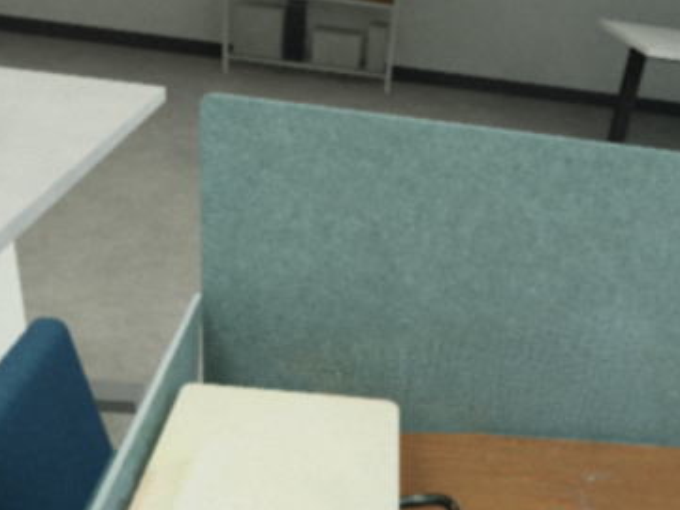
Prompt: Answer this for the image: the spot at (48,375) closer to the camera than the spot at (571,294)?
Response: Nope

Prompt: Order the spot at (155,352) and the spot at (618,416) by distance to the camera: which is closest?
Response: The spot at (618,416)

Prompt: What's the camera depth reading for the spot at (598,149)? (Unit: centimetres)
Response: 53.4 cm

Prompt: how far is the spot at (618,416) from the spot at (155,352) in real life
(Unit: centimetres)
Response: 145.3 cm

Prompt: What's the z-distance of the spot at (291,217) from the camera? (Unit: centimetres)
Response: 57.7 cm

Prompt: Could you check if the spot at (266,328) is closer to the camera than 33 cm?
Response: Nope

